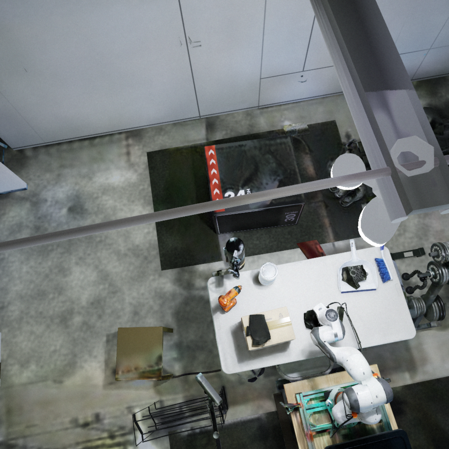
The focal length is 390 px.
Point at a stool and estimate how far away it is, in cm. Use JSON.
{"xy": [147, 341], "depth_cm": 299.5}
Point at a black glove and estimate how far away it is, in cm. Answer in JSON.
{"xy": [262, 333], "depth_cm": 218.4}
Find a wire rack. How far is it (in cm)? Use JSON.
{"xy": [137, 425], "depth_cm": 238.7}
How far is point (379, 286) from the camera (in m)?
2.475
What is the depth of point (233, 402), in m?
3.064
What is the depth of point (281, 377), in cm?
311.3
